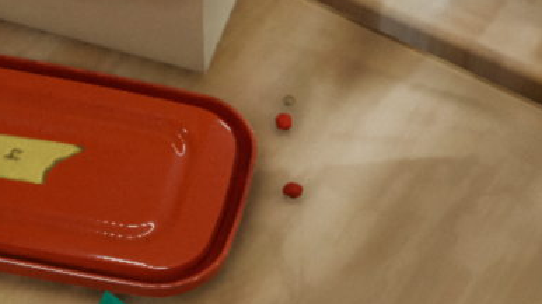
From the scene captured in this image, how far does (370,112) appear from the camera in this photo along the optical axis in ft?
4.13

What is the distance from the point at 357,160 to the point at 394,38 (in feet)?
0.26

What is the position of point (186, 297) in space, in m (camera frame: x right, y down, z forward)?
(-0.038, 0.066, 1.190)

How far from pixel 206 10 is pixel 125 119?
8.7 centimetres

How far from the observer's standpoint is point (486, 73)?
4.243 feet

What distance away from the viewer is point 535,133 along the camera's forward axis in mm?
1253

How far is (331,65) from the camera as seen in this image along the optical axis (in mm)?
1278

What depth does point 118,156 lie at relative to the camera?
4.010 feet

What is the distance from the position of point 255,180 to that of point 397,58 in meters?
0.10

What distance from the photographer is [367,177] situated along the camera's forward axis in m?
1.24

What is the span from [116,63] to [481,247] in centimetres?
20.4

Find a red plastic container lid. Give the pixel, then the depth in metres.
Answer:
(88, 201), 1.206 metres

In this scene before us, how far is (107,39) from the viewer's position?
1.27 metres

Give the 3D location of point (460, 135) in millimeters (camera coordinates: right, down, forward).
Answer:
(90, -8, 1251)

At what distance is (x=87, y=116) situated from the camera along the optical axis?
4.059 ft
